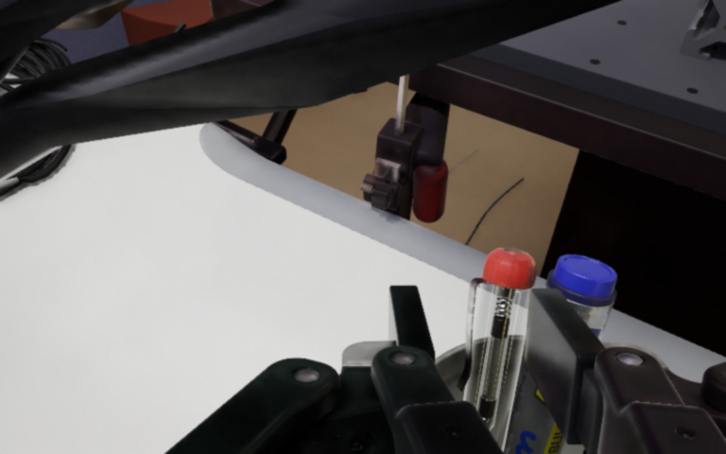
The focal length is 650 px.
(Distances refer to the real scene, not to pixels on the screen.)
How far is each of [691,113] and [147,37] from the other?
1.44 m

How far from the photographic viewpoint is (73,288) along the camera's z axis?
34.3 cm

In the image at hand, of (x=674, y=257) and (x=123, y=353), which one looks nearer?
(x=123, y=353)

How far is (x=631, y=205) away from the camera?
587 mm

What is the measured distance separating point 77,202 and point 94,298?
7.8 centimetres

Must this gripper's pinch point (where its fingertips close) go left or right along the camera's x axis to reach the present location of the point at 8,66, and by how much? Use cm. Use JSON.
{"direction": "left", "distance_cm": 6.5}

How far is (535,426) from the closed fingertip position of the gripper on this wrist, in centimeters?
4.9

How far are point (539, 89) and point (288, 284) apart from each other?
0.557 ft

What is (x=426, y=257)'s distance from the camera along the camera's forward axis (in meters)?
0.36

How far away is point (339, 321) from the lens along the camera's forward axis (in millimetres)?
330

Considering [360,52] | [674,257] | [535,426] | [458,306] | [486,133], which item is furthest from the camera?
[486,133]

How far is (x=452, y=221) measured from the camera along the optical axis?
1.41 meters

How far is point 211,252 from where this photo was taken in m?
0.36

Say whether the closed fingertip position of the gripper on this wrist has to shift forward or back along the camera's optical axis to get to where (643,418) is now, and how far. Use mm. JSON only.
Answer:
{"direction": "back", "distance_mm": 72}

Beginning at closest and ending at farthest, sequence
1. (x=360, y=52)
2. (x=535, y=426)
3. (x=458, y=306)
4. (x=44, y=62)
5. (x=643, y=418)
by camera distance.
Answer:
1. (x=360, y=52)
2. (x=643, y=418)
3. (x=535, y=426)
4. (x=458, y=306)
5. (x=44, y=62)

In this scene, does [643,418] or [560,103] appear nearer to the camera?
[643,418]

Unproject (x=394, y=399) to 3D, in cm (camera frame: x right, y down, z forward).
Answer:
(0.5, 2.9, 10.9)

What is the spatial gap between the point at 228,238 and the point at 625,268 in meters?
0.43

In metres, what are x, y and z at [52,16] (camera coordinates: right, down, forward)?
(-0.017, -0.012, 0.037)

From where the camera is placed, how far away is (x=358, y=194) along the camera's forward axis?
1.47 m

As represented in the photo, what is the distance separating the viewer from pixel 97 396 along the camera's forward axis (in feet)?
0.98

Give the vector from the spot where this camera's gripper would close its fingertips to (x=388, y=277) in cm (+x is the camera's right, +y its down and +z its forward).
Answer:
(-1.4, 0.3, 18.1)

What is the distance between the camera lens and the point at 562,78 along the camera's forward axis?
351 millimetres

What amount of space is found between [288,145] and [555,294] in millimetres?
1459

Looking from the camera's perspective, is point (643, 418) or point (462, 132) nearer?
point (643, 418)

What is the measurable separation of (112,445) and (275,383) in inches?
8.03

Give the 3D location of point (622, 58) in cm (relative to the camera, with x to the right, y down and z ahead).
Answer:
(13.9, -9.0, 34.9)
